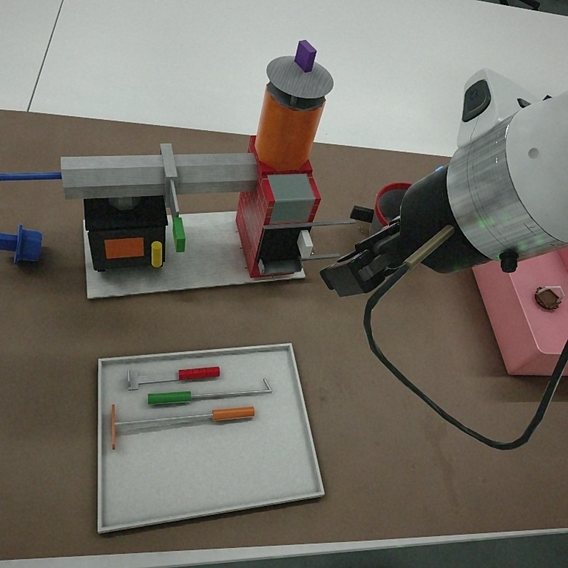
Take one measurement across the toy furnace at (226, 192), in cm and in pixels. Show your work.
Real size ≈ 34.5 cm
Edge pixels: (83, 225), (311, 174)
Apparent size = √((311 − 83)² + (225 − 174)²) = 234 px
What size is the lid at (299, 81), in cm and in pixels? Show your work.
Real size ≈ 8.5 cm
Edge pixels: (281, 56), (318, 107)
Apparent size = √((318 − 281)² + (107 − 56)²) = 63 px
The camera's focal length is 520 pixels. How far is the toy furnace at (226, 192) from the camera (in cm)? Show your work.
Depth = focal length × real size ÷ apparent size = 520 × 34.5 ÷ 234 = 76.7 cm
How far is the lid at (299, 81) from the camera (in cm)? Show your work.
Depth = focal length × real size ÷ apparent size = 520 × 8.5 ÷ 63 = 70.2 cm
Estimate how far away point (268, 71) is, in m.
0.677
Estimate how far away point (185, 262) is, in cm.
88.5
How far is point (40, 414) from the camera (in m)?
0.704
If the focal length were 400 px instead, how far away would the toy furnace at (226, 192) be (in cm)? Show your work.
Depth = focal length × real size ÷ apparent size = 400 × 34.5 ÷ 234 = 59.0 cm
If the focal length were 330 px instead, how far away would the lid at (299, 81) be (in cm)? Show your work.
Depth = focal length × real size ÷ apparent size = 330 × 8.5 ÷ 63 = 44.5 cm
